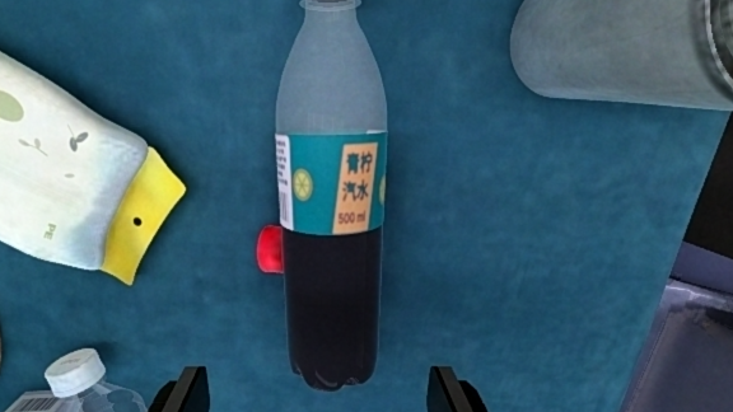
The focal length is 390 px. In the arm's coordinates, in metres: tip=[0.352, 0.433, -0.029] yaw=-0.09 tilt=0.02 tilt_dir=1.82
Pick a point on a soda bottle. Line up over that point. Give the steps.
Soda bottle: pixel (322, 294)
Spot straight below the gripper: (320, 298)
Offset right in the picture ≈ 0.001 m
Offset up in the picture ≈ 0.003 m
Picture right, in the arm's axes = (cos(yaw), sin(yaw)) = (cos(-0.09), sin(-0.09)) = (0.996, -0.090)
Picture up, in the arm's axes = (-sin(yaw), cos(yaw)) = (0.090, 0.996)
Move = offset right × picture right + offset up × picture up = 0.001 × (0.996, -0.090) + 0.003 × (0.090, 0.996) = (0.001, 0.003) m
New position = tip + move = (0.352, 0.433) + (0.001, 0.003) = (0.353, 0.436) m
Length of the move = √(0.001² + 0.003²) = 0.003 m
Lined up before moving (within 0.02 m)? 0.003 < 0.02, so yes
